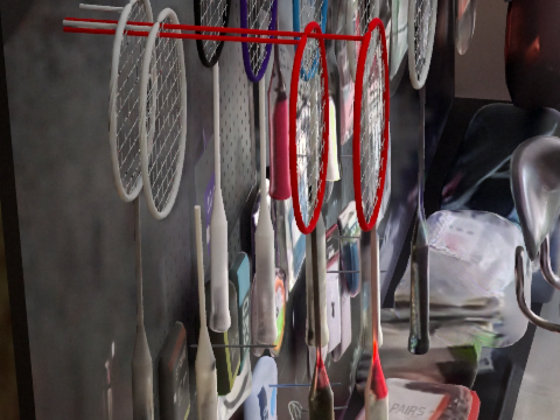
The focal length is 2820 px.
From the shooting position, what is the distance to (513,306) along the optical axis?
5.558 meters

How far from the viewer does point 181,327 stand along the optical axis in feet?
13.231

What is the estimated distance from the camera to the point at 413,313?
3858 mm

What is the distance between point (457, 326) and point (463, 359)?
0.090 metres

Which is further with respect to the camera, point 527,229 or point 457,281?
point 457,281

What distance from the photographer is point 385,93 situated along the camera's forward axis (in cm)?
342.6

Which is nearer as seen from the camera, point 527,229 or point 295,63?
point 295,63

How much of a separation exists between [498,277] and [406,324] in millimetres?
212

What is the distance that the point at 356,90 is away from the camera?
10.617 ft

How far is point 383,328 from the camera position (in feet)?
18.353

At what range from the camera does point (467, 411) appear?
5.316 m

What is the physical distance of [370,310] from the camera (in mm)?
3864

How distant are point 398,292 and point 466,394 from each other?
14.39 inches

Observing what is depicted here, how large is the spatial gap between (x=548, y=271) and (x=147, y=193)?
6.301 ft

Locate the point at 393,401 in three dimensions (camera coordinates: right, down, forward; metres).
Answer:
(0.215, 0.362, 5.319)

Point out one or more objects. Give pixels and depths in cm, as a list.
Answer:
- racket (421, 244): 380.3 cm

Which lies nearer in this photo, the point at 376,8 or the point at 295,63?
the point at 295,63

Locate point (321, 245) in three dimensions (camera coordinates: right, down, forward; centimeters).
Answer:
(5.6, 4.8, 382.3)
